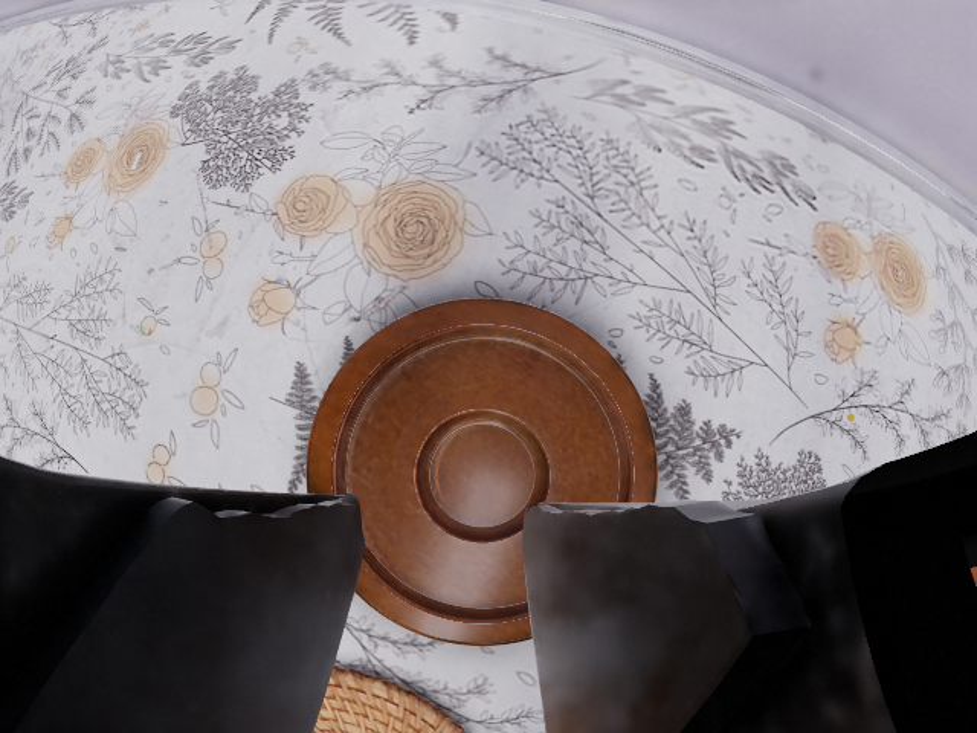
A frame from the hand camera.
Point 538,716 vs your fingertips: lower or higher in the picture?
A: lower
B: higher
A: lower
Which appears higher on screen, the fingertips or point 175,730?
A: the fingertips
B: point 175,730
A: the fingertips
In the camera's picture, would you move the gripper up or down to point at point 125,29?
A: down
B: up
B: up
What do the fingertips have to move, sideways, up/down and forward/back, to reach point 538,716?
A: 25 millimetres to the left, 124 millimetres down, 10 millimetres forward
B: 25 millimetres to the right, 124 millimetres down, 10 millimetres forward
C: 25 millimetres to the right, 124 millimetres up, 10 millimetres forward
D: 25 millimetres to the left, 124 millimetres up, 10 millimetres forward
B: 25 millimetres to the right, 124 millimetres down, 10 millimetres forward
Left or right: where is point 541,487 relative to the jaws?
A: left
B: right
B: right
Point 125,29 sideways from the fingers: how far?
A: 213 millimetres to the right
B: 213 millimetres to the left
B: 213 millimetres to the left
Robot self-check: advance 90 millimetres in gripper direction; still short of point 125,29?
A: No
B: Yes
B: Yes
